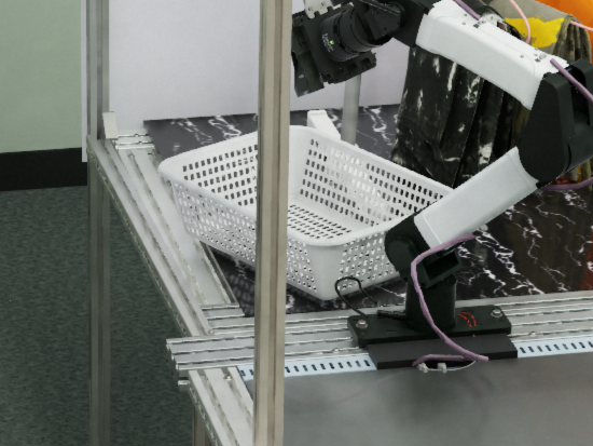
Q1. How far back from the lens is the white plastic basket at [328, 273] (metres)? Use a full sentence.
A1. The camera sees the white plastic basket at [328, 273] at a depth of 3.89 meters.

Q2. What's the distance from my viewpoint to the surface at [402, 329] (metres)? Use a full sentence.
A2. From the lens, the surface at [402, 329] is about 3.82 meters away.

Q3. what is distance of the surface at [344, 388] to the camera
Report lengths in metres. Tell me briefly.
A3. The camera depth at the surface at [344, 388] is 3.71 meters.

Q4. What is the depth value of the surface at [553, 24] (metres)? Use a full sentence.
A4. By my estimate, the surface at [553, 24] is 4.19 meters from the camera.

